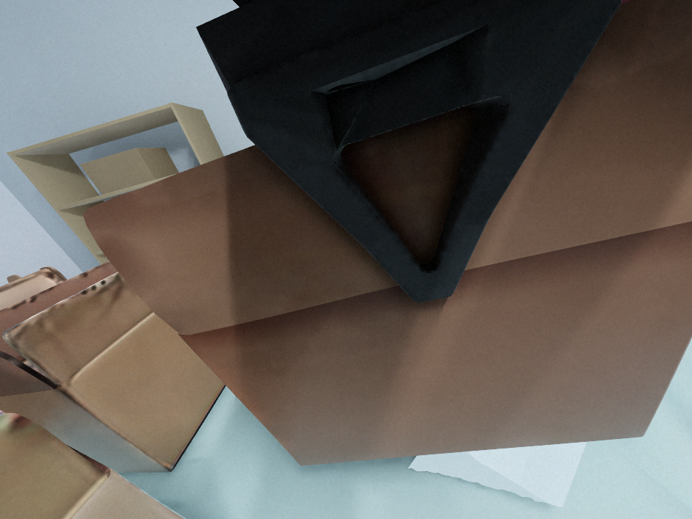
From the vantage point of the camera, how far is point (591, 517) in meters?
0.141

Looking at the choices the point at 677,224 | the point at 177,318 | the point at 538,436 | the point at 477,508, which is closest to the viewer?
the point at 677,224

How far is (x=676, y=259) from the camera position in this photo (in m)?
0.071

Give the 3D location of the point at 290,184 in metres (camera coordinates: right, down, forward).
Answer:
(-0.017, -0.023, 0.073)

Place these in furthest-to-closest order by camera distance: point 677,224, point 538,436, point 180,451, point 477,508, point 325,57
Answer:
point 180,451 > point 477,508 > point 538,436 > point 677,224 > point 325,57

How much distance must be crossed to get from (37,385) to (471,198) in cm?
31.5

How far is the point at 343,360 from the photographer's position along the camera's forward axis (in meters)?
0.109

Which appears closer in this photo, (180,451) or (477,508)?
(477,508)

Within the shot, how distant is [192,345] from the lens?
0.110 m

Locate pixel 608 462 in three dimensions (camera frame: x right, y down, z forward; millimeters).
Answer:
(193, 149, 158)

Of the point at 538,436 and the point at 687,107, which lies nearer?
the point at 687,107

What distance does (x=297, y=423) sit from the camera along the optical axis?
138mm

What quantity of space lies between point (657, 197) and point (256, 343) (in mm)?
151

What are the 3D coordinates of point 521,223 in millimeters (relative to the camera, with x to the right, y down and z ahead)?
(57, -11, 71)

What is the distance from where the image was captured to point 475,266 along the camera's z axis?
0.079 metres

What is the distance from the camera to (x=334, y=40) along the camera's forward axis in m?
0.037

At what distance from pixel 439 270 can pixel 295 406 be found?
11.1 cm

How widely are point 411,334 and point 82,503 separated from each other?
0.520 feet

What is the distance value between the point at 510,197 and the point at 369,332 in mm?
72

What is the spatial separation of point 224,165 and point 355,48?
0.052m

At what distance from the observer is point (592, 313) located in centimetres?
8.4

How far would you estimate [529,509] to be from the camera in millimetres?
152

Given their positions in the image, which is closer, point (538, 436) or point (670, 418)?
point (538, 436)
